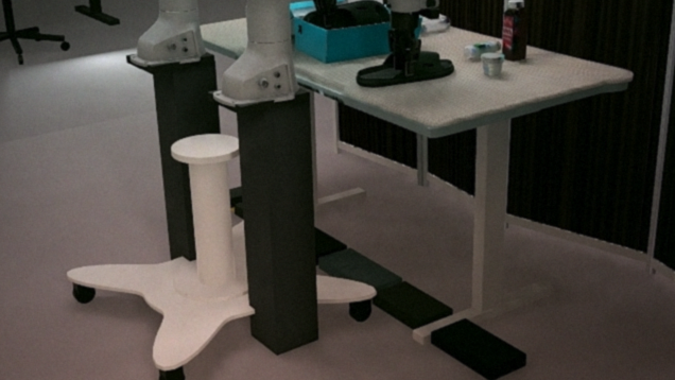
Compute the depth of the dark bottle at x=511, y=30 in camera coordinates. Approx. 2.82 metres
Need the closer of the point at x=336, y=261 and the flat black slab at x=466, y=347 to the camera. The flat black slab at x=466, y=347
Along the viewing direction, how far away is the point at x=271, y=6? Approx. 2.45 metres
How far from the camera would you say the point at x=332, y=67 is? Approx. 2.85 metres
From where this photo was taken, how far away is the point at x=271, y=322? Approx. 2.76 metres
How far into the scene is the point at x=295, y=309, counting from the camera? Approx. 2.76 metres
Need depth of the point at x=286, y=119 from the camera. Approx. 2.56 metres
Estimate how far from the lens the point at x=340, y=38 is. Approx. 2.88 metres
